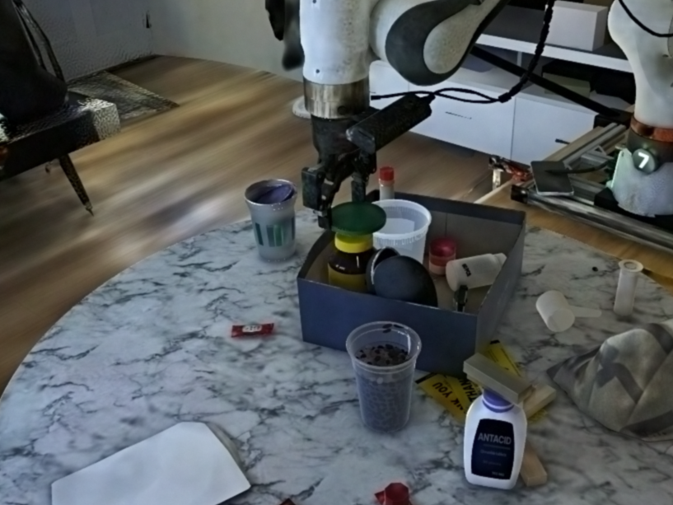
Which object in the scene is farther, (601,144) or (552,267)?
(601,144)

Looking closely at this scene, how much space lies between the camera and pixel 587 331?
1162mm

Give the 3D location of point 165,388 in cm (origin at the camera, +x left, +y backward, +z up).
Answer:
(24.1, -109.2, -19.2)

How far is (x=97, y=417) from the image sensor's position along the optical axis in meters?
1.047

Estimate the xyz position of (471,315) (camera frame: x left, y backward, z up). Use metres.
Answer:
(-0.178, -1.013, -0.083)

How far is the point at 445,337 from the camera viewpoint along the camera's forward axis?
1049mm

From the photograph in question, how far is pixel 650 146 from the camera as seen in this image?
135.6 cm

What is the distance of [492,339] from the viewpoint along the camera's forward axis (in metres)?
1.155

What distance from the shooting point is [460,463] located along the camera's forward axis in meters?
0.948

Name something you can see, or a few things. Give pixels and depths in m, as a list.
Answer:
- small jar (440, 246): 1.283 m
- clear plastic cup (390, 409): 0.972 m
- green round lid (350, 213): 1.125 m
- striped cloth (656, 383): 0.970 m

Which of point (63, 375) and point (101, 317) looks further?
point (101, 317)

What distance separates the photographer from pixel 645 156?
1361 mm

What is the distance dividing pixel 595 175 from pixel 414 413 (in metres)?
0.878

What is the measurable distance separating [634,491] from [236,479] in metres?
0.472

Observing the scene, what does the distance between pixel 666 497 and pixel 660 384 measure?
0.144 m

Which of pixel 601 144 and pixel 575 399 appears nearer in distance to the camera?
pixel 575 399

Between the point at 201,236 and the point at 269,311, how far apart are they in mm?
296

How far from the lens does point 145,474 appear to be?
37.08 inches
